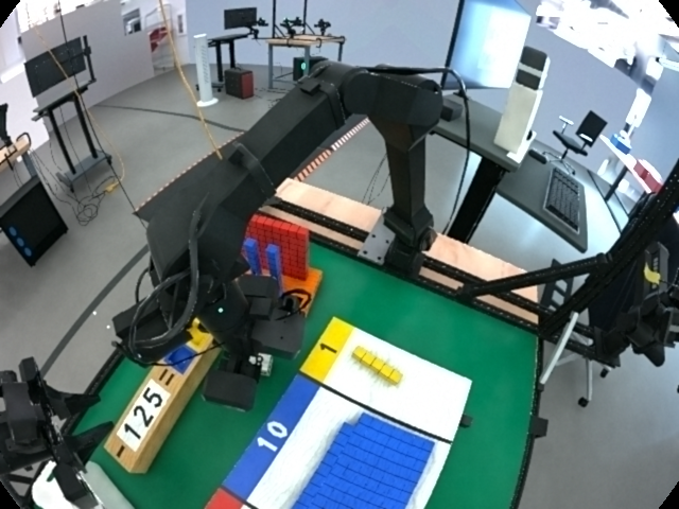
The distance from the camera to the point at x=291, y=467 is 25.3 cm.
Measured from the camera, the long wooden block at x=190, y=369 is 35.2 cm away.
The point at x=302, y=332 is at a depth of 30.8 cm.
